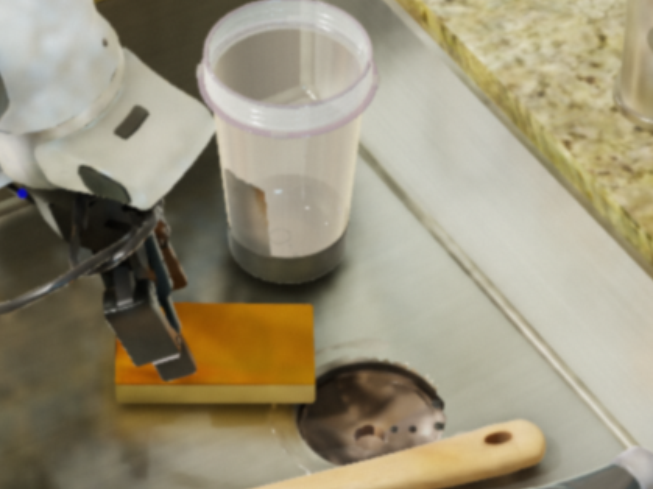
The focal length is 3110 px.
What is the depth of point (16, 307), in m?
1.593
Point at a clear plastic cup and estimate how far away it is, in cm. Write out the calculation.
Position in the image: (287, 225)
Edge pixels: (220, 152), (361, 125)
Size in pixels = √((361 − 220)² + (152 − 125)²) = 144 px
Real size ≈ 8.5 cm
Depth = focal length × real size / size in pixels = 3110 × 8.5 / 144 = 183.6 cm
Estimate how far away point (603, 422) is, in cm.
179.3
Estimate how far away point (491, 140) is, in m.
1.797
